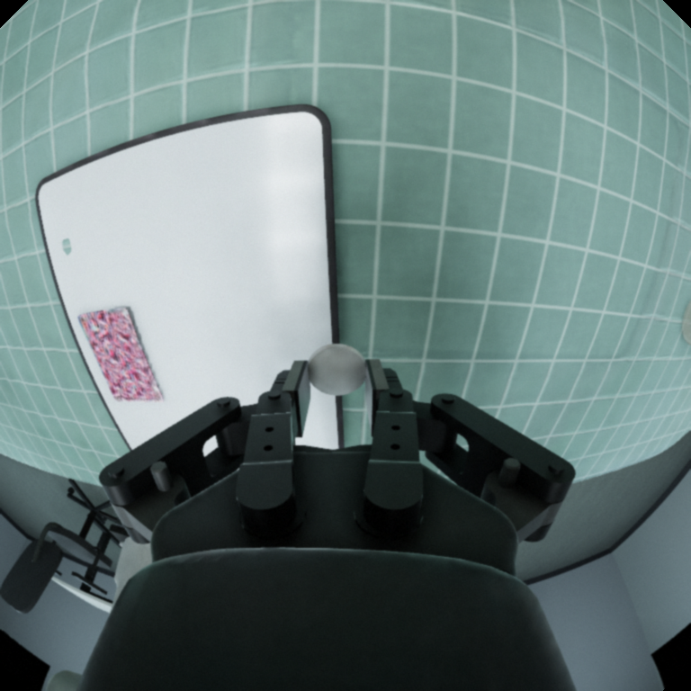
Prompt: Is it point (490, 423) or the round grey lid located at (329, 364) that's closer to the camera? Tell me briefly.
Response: Closer: point (490, 423)

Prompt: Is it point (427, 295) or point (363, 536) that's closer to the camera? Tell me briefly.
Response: Closer: point (363, 536)

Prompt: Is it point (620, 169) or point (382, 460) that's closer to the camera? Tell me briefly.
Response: Closer: point (382, 460)

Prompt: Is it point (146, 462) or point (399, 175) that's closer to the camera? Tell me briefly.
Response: Closer: point (146, 462)

